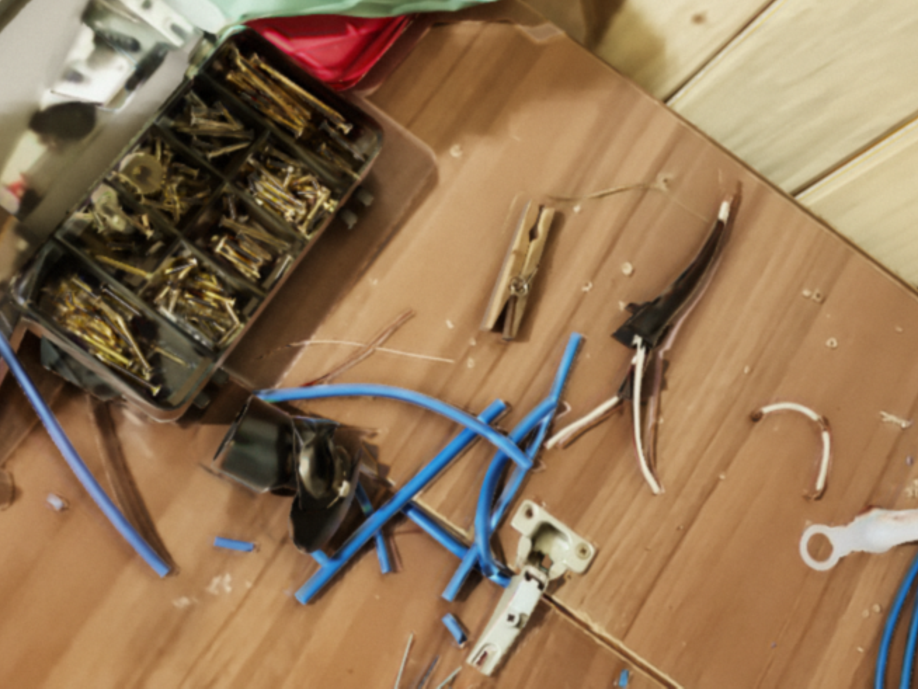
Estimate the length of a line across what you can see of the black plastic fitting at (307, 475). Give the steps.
Physical size ≈ 6.7 cm
Edges: (240, 411), (346, 512)
Size in the image = sqrt((346 - 240)^2 + (512 - 411)^2) = 146 px
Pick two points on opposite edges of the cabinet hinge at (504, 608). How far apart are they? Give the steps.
Physical size ≈ 7.9 cm
Edges: (468, 663), (562, 522)
Size in the image = sqrt((562 - 468)^2 + (663 - 522)^2) = 169 px
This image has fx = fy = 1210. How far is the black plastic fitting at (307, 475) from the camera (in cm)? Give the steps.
Distance from the camera = focal length * physical size / size in the image = 1210 * 6.7 / 146 = 55.5 cm
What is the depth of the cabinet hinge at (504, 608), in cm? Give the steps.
Distance from the camera = focal length * physical size / size in the image = 1210 * 7.9 / 169 = 56.6 cm
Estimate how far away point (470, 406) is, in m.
0.584
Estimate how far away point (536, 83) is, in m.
0.634
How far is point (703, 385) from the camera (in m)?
0.617
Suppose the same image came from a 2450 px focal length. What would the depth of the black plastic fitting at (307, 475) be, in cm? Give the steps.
Distance from the camera = focal length * physical size / size in the image = 2450 * 6.7 / 146 = 112.4 cm
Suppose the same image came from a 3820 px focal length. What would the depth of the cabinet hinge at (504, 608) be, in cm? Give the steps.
Distance from the camera = focal length * physical size / size in the image = 3820 * 7.9 / 169 = 178.6 cm
